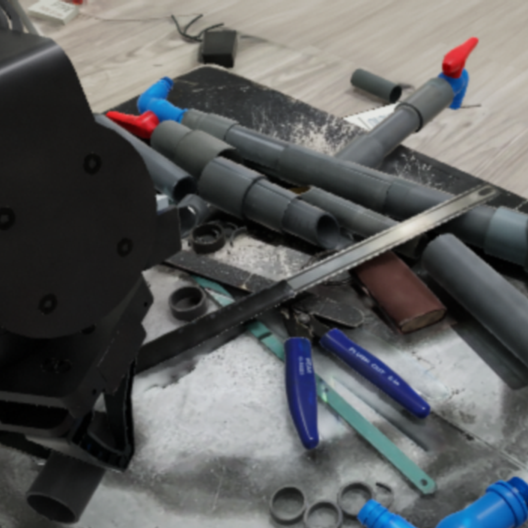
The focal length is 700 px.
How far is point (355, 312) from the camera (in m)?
0.503
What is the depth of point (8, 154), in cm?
15.6
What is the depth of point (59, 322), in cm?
18.2
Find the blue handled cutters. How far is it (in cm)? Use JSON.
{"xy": [301, 343], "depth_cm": 47.2}
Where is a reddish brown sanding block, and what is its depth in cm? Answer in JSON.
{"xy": [409, 297], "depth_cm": 49.4}
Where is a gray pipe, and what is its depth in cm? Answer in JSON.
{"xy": [516, 316], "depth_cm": 45.9}
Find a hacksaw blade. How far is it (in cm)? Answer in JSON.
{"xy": [291, 283], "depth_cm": 50.4}
